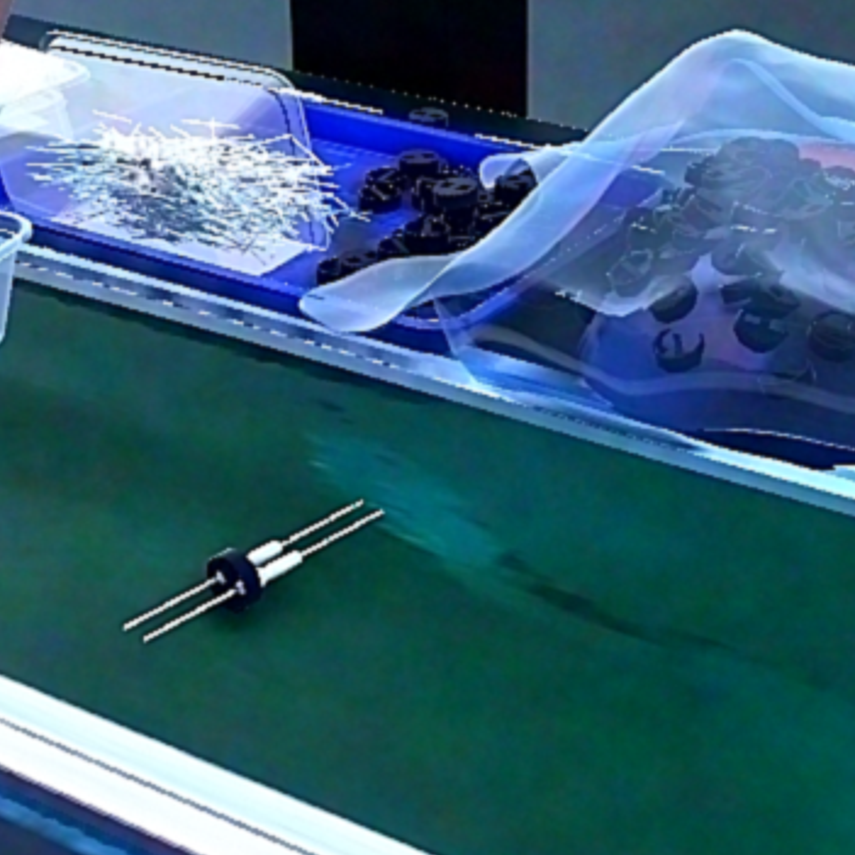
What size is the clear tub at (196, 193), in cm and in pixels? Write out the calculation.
Real span ~ 18.1 cm
Opposite edges: (2, 107), (319, 186)
Apparent span = sqrt((319 - 2)**2 + (186 - 107)**2) = 327 px
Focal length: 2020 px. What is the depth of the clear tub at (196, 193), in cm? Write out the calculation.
Distance from the camera = focal length * real span / apparent span = 2020 * 18.1 / 327 = 111.8 cm
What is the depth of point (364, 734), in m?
0.780
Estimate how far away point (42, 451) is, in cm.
98.2
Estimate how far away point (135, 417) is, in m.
1.012
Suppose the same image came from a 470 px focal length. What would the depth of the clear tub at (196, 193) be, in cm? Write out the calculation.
Distance from the camera = focal length * real span / apparent span = 470 * 18.1 / 327 = 26.0 cm
